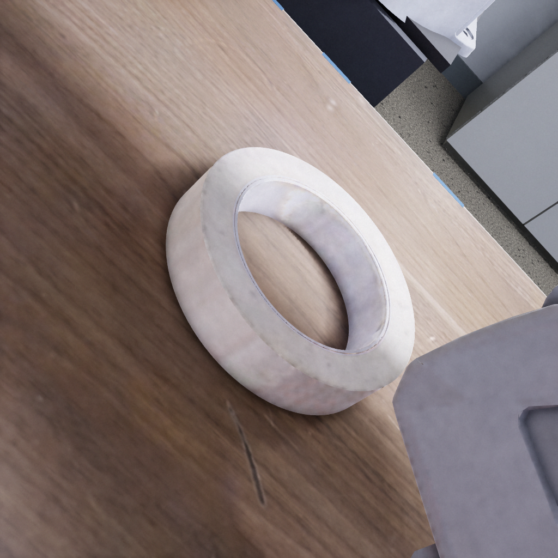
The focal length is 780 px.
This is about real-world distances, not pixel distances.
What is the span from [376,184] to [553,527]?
0.270 meters

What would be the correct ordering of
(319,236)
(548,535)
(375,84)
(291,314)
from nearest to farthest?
(548,535)
(291,314)
(319,236)
(375,84)

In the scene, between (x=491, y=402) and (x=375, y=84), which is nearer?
(x=491, y=402)

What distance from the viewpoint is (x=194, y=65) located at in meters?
0.379

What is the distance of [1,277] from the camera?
9.76 inches

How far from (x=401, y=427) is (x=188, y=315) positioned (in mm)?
95

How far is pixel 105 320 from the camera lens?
0.872 ft

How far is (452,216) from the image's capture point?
47.7 centimetres

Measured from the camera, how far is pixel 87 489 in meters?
0.230

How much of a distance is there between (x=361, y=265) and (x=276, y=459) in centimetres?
10.6

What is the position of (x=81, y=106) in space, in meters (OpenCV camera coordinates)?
(-0.079, -0.069, 0.312)

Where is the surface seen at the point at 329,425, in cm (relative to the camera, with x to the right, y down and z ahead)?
(2.0, 5.8, 31.2)

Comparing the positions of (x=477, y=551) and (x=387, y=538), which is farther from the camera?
(x=387, y=538)

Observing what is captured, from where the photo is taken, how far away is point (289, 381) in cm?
28.5

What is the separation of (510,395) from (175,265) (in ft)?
0.450

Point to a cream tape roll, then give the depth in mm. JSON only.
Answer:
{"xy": [223, 280], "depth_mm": 277}

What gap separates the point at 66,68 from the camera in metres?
0.318

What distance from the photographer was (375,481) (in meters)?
0.312
